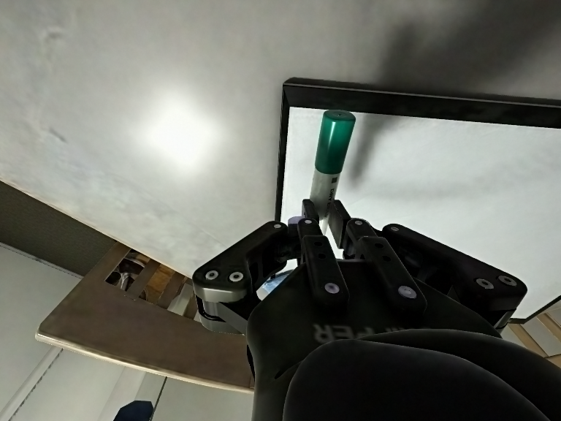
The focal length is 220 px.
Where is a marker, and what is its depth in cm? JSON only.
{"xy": [328, 188], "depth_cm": 14.8}
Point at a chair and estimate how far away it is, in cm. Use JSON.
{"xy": [121, 340], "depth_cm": 39.3}
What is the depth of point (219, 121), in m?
0.26
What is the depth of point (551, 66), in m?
0.22
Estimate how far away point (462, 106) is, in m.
0.23
